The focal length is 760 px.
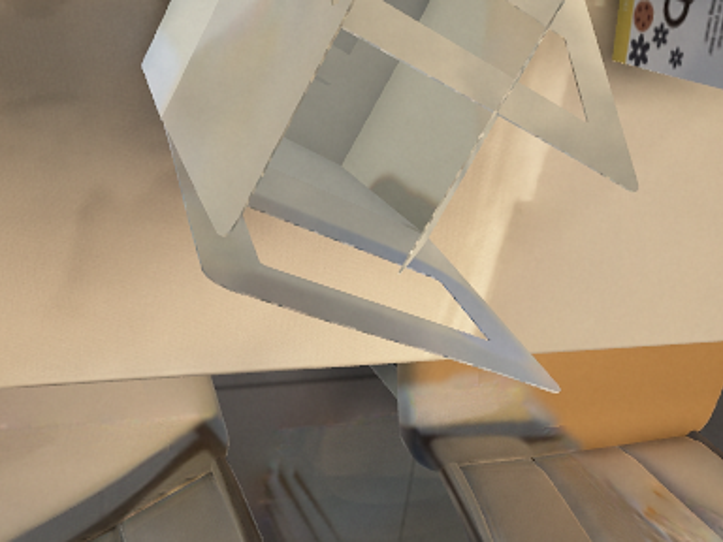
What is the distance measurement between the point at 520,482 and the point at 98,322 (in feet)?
1.78

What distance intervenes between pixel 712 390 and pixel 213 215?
877 millimetres

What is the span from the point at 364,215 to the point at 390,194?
61 millimetres

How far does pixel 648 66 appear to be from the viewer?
0.36m

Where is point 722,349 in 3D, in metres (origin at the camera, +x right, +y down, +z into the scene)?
(0.411, 0.089, 0.871)

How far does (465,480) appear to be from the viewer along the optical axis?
0.78m

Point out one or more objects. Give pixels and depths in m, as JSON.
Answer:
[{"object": "gift box", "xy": [353, 74], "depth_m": 0.343}]

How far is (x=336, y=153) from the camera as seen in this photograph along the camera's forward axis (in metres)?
0.36

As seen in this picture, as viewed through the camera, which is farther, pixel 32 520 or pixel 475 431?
pixel 475 431

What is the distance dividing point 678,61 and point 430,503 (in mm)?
1232

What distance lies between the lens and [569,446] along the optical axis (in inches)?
33.59

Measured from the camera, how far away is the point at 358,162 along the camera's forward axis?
1.130 ft

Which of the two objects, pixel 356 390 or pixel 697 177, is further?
pixel 356 390

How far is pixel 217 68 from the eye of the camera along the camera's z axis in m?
0.19

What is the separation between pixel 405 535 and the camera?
1462mm

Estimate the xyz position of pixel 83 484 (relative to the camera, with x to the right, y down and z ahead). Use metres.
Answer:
(-0.246, 0.189, 0.667)

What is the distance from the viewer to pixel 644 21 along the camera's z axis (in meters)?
0.36

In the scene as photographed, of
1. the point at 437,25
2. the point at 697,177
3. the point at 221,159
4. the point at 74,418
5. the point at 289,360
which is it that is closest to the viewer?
the point at 221,159
